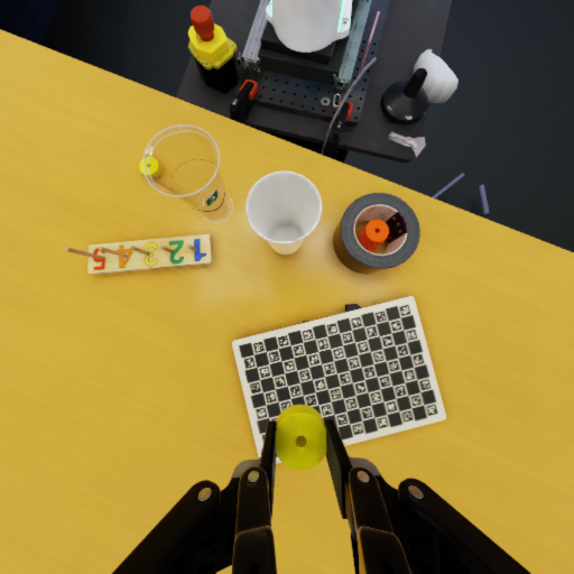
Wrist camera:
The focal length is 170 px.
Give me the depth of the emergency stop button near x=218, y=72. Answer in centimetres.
38.6 cm.

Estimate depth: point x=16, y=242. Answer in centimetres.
31.7 cm.

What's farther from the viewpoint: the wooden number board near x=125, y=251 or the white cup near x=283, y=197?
The wooden number board.

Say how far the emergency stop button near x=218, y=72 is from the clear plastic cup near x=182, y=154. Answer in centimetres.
32.2 cm.

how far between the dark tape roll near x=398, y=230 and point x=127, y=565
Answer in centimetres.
35.7 cm.

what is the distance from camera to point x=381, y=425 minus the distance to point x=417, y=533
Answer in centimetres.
21.0 cm.

